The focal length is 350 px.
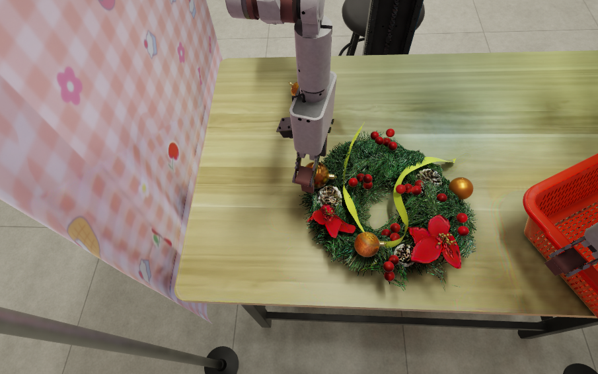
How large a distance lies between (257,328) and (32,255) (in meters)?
1.005

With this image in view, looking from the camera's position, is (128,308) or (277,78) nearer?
(277,78)

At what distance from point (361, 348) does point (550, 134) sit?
34.66 inches

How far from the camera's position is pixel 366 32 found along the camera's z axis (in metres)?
1.110

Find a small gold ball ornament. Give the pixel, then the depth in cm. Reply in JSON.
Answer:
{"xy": [462, 187], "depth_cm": 60.1}

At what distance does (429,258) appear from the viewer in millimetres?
536

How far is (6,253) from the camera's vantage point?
1.451m

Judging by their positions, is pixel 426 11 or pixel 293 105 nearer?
pixel 293 105

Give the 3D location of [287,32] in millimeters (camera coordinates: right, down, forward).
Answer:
(-71, -898, 2055)

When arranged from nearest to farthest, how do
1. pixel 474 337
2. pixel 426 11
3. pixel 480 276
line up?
pixel 480 276 < pixel 474 337 < pixel 426 11

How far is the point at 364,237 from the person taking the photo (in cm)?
53.5

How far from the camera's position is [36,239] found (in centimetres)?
147.7

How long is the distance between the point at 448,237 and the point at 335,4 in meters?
1.998

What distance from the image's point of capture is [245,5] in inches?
13.37

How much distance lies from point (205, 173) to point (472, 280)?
0.537m

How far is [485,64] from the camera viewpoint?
2.768 ft

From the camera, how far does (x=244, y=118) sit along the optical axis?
0.796 metres

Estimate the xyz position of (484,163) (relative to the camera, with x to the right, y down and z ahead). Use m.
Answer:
(0.368, -0.047, 0.713)
